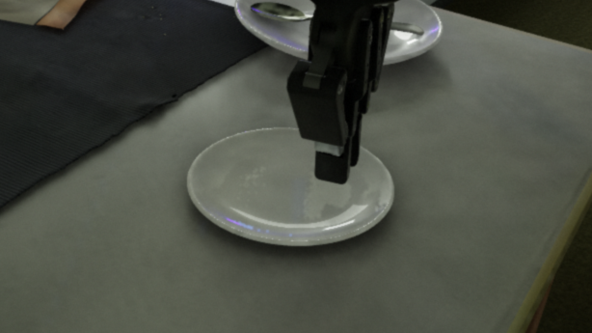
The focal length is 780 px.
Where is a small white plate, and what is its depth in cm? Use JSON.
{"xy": [245, 169], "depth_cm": 54.7}
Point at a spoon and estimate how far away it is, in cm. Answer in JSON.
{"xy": [273, 11], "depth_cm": 74.3}
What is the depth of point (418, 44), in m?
0.721
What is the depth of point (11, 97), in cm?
60.2
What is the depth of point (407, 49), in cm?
71.7
